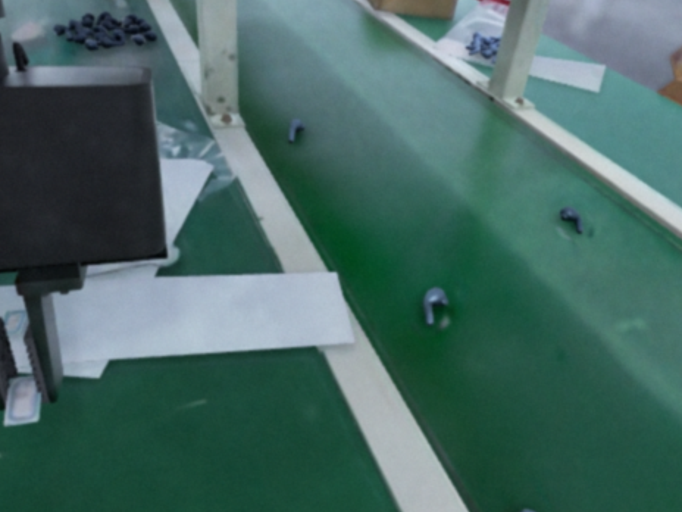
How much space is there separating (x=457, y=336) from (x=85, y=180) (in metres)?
0.324

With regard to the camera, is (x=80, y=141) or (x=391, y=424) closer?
(x=80, y=141)

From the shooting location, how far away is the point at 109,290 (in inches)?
18.23

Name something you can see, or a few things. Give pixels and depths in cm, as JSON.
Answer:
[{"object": "white paper sheet", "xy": [271, 317], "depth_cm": 45.2}, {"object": "clear plastic bag", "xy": [169, 146], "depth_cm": 65.6}]

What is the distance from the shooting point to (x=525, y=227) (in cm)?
61.4

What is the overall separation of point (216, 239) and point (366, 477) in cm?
27.0

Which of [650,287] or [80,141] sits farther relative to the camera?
[650,287]

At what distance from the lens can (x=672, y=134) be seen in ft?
2.780

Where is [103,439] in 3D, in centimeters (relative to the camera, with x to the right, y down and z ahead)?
(-14.7, 11.3, 36.0)

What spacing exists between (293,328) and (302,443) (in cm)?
9.8

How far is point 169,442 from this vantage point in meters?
0.363

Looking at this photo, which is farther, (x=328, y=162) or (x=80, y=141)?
(x=328, y=162)

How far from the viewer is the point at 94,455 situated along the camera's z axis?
0.351 meters

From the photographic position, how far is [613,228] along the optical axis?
628mm

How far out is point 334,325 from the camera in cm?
44.8

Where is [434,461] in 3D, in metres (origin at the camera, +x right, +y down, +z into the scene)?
(0.059, 0.130, 0.365)

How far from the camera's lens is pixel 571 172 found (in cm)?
72.6

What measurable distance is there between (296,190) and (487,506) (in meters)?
0.384
